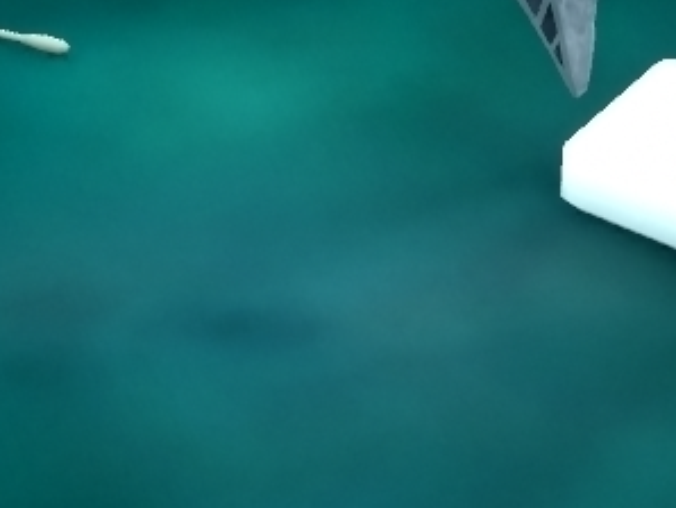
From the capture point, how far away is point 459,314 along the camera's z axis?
115.5 cm

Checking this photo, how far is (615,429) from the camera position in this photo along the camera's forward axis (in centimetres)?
111.8

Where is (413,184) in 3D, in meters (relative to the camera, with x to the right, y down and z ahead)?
(0.020, -0.018, 1.200)

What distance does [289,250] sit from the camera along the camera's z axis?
1176 millimetres

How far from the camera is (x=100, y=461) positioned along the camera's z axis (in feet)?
3.633

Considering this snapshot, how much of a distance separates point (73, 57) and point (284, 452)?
7.10 inches

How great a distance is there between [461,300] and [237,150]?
0.088 meters

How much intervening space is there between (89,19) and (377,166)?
4.16 inches

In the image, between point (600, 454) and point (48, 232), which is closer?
point (600, 454)

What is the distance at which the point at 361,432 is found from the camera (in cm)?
111.7

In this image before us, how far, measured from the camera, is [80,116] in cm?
122.4

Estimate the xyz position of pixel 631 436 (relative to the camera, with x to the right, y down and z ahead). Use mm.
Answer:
(72, 45, 1116)

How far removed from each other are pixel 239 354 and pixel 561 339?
0.268 ft

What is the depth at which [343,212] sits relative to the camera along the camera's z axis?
3.904 ft

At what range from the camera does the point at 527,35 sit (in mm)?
1256
